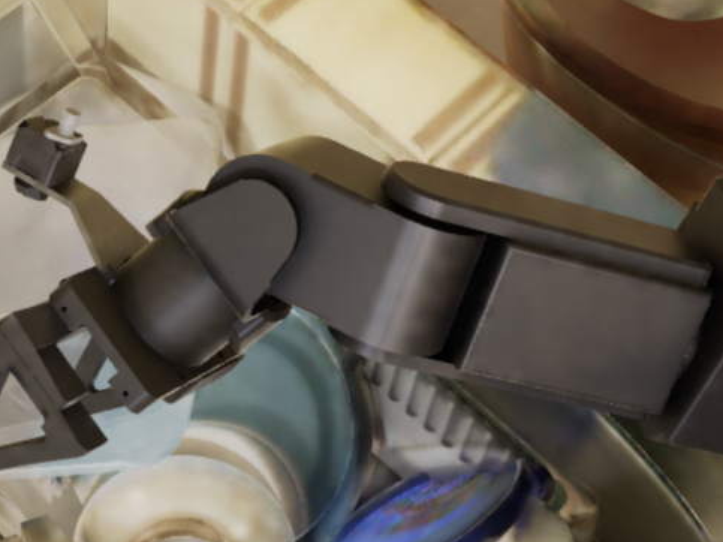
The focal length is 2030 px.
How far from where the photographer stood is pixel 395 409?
4.119 ft

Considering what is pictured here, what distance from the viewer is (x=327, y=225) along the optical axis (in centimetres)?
84.1

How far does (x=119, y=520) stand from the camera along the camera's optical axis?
3.697 ft

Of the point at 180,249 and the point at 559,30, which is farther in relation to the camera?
the point at 559,30

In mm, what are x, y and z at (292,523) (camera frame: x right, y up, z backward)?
(-41, -151, -1214)

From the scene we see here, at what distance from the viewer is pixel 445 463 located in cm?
125.0

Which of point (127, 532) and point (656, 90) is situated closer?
point (127, 532)

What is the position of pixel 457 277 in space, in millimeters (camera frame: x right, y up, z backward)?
(40, -3, -844)

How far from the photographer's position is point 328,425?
1.227 metres

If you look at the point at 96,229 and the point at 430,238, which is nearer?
the point at 430,238

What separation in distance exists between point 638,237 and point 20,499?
0.520 meters

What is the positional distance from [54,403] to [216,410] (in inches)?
13.72

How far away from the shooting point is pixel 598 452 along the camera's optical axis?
1.127 m

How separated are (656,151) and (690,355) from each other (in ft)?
1.423

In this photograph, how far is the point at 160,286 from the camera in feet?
2.878

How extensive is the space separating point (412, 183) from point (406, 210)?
0.038 ft

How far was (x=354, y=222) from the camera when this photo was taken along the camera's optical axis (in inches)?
32.93
